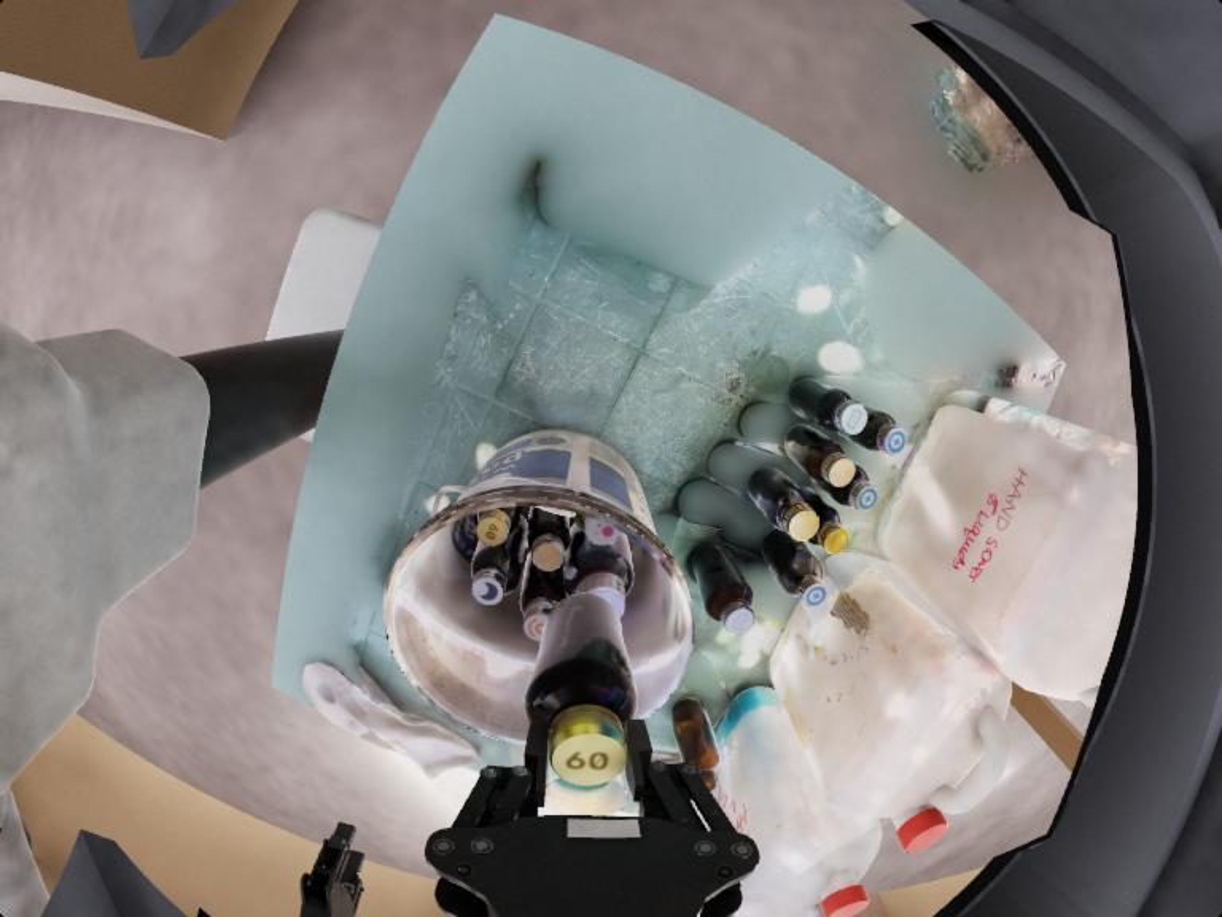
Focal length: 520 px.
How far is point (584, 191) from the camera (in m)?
0.458
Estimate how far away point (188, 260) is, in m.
1.077
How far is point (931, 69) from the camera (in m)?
1.020
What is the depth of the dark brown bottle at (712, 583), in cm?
53.1
